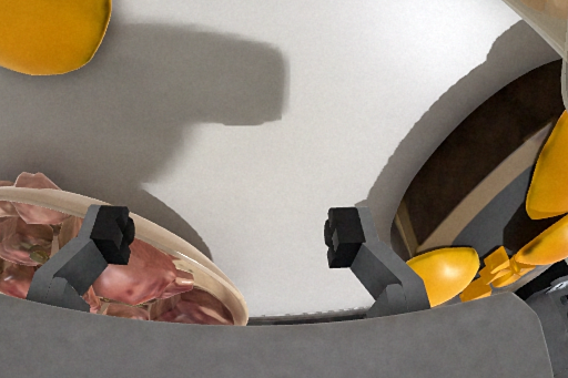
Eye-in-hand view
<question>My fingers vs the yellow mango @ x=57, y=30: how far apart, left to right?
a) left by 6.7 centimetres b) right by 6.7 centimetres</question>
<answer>a</answer>
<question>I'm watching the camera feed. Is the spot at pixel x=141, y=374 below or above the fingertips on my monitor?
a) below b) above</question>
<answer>a</answer>
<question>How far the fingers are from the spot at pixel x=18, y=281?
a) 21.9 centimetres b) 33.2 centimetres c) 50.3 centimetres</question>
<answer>a</answer>
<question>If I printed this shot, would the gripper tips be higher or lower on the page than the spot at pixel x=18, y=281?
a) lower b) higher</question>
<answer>b</answer>
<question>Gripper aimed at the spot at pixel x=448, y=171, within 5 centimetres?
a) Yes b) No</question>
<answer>b</answer>
